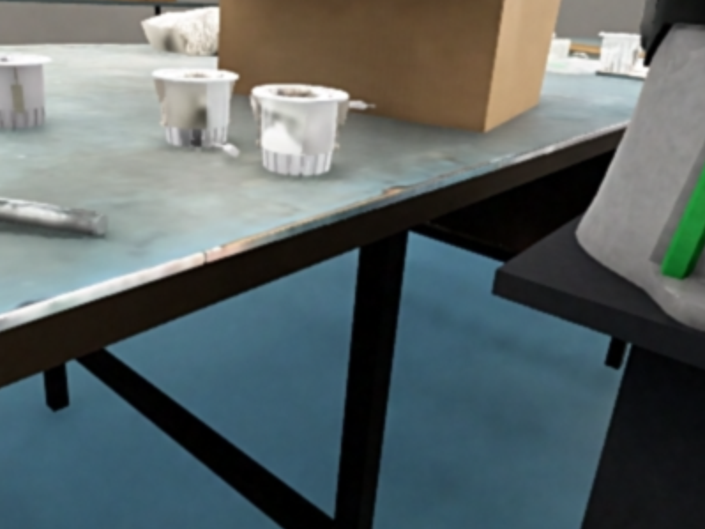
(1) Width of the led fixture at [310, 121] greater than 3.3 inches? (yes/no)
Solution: no
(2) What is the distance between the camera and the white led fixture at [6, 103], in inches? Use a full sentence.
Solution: The camera sees the white led fixture at [6, 103] at a depth of 19.8 inches.
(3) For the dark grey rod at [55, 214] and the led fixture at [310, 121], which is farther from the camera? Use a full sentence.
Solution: Between the dark grey rod at [55, 214] and the led fixture at [310, 121], the more distant from the lens is the led fixture.
